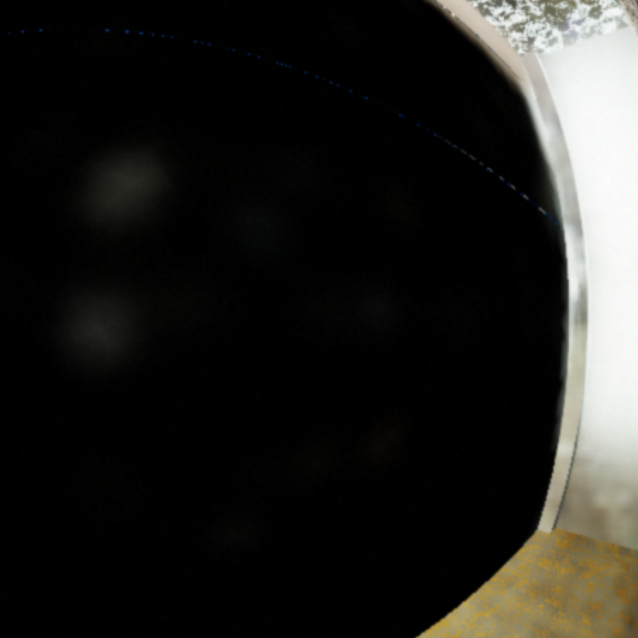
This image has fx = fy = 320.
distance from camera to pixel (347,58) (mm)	501
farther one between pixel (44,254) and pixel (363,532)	pixel (363,532)
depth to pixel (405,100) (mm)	580
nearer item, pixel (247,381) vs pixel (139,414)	pixel (139,414)
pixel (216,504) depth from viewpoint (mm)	384
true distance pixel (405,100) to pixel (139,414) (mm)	773
